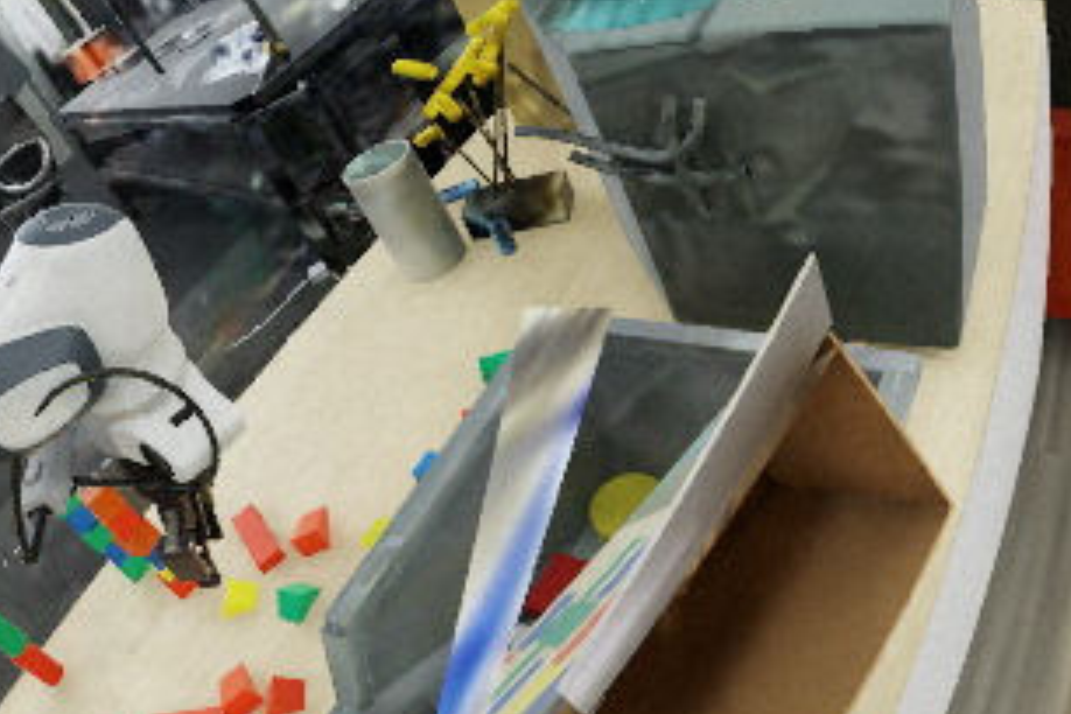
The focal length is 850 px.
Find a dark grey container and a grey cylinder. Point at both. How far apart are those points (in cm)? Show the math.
Dark grey container: pixel (810, 113), depth ≈ 52.3 cm
Grey cylinder: pixel (400, 211), depth ≈ 95.8 cm
Gap across the image ≈ 30.4 cm
Depth gap = 95.8 − 52.3 = 43.5 cm
Total distance = √(gap across the image² + depth gap²) = √(30.4² + 43.5²) = 53.1 cm
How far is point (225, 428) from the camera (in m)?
0.568
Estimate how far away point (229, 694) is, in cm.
70.2
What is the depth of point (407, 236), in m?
0.981
